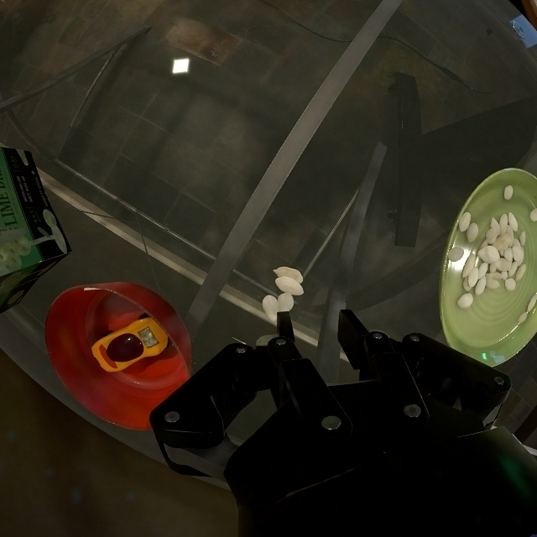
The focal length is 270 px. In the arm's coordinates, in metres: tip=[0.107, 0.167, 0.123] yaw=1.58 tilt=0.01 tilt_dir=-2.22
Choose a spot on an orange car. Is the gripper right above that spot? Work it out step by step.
Orange car: at (134, 339)
Where the gripper would land: (307, 306)
Error right in the image: about -0.127 m
Error up in the image: about -0.018 m
Image right, in the arm's axes = (cos(yaw), sin(yaw)) = (cos(1.58), sin(1.58)) = (-0.009, 1.000)
Image up, in the arm's axes = (-sin(yaw), cos(yaw)) = (-1.000, -0.009)
Move = error right * image right + error up * image up = -0.127 * (-0.009, 1.000) + (-0.018) * (-1.000, -0.009) = (0.019, -0.127) m
Target = tip + move = (0.107, 0.167) + (0.019, -0.127) = (0.126, 0.040) m
Length of the move = sqrt(0.019^2 + (-0.127)^2) = 0.128 m
Lined up (within 0.02 m)? 0.128 >= 0.02, so no
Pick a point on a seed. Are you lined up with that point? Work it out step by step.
Seed: at (271, 311)
Where the gripper would land: (307, 306)
Error right in the image: about -0.026 m
Error up in the image: about -0.002 m
Image right, in the arm's axes = (cos(yaw), sin(yaw)) = (cos(1.58), sin(1.58)) = (-0.009, 1.000)
Image up, in the arm's axes = (-sin(yaw), cos(yaw)) = (-1.000, -0.009)
Move = error right * image right + error up * image up = -0.026 * (-0.009, 1.000) + (-0.002) * (-1.000, -0.009) = (0.002, -0.026) m
Target = tip + move = (0.107, 0.167) + (0.002, -0.026) = (0.109, 0.141) m
Length of the move = sqrt(0.002^2 + (-0.026)^2) = 0.026 m
Lined up (within 0.02 m)? 0.026 >= 0.02, so no
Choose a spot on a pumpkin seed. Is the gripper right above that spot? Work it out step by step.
Pumpkin seed: at (491, 254)
Where the gripper would land: (307, 306)
Error right in the image: about 0.163 m
Error up in the image: about 0.040 m
Image right, in the arm's axes = (cos(yaw), sin(yaw)) = (cos(1.58), sin(1.58)) = (-0.009, 1.000)
Image up, in the arm's axes = (-sin(yaw), cos(yaw)) = (-1.000, -0.009)
Move = error right * image right + error up * image up = 0.163 * (-0.009, 1.000) + 0.040 * (-1.000, -0.009) = (-0.041, 0.163) m
Target = tip + move = (0.107, 0.167) + (-0.041, 0.163) = (0.066, 0.330) m
Length of the move = sqrt((-0.041)^2 + 0.163^2) = 0.168 m
Lined up (within 0.02 m)? 0.168 >= 0.02, so no
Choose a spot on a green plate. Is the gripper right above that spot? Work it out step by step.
Green plate: at (497, 334)
Where the gripper would land: (307, 306)
Error right in the image: about 0.206 m
Error up in the image: about -0.042 m
Image right, in the arm's axes = (cos(yaw), sin(yaw)) = (cos(1.58), sin(1.58)) = (-0.009, 1.000)
Image up, in the arm's axes = (-sin(yaw), cos(yaw)) = (-1.000, -0.009)
Move = error right * image right + error up * image up = 0.206 * (-0.009, 1.000) + (-0.042) * (-1.000, -0.009) = (0.040, 0.206) m
Target = tip + move = (0.107, 0.167) + (0.040, 0.206) = (0.147, 0.373) m
Length of the move = sqrt(0.040^2 + 0.206^2) = 0.210 m
Lined up (within 0.02 m)? 0.210 >= 0.02, so no
